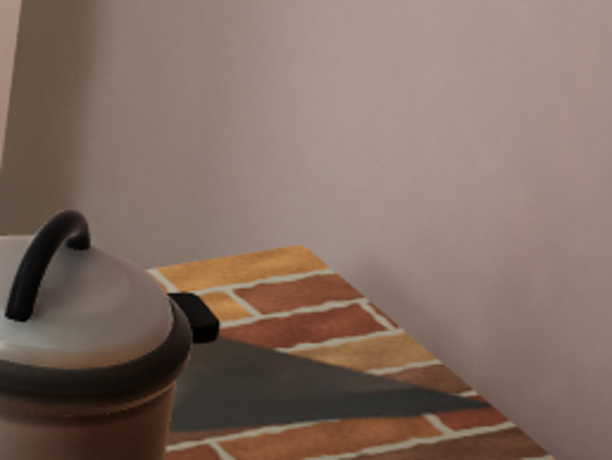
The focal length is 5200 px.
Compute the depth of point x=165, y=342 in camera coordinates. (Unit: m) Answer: 4.47
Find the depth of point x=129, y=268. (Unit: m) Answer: 4.53
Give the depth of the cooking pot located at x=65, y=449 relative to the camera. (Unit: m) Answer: 4.43
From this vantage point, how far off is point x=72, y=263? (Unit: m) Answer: 4.51
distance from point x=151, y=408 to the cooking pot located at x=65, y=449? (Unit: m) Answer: 0.09
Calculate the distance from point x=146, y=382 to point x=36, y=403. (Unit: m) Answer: 0.10
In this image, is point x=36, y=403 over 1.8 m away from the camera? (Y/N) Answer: Y
